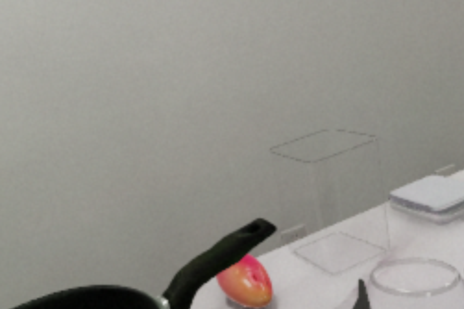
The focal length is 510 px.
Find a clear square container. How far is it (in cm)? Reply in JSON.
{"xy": [329, 193], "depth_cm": 66.7}
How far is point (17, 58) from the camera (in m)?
1.31
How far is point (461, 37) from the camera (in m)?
1.83
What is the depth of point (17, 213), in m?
1.37
